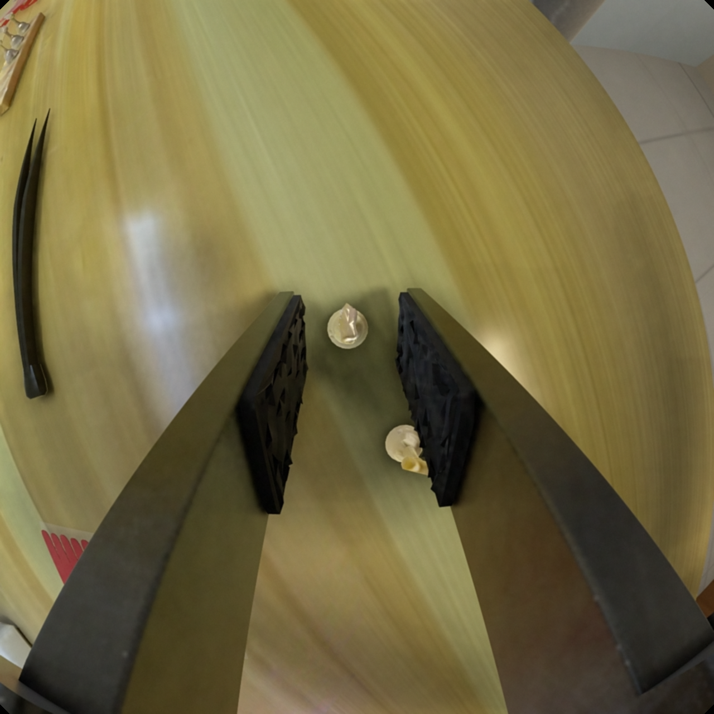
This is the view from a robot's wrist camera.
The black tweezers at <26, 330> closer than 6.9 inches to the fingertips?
yes
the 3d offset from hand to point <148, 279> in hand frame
left: 2.7 inches / up: 0.6 inches / forward: 0.8 inches
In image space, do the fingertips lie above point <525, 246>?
no
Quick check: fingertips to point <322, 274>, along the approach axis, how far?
0.7 inches
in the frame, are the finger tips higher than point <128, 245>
no
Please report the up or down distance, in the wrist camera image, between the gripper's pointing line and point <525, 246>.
up: 0.9 inches
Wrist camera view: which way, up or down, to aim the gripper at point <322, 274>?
up
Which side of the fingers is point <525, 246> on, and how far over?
right: 2.4 inches
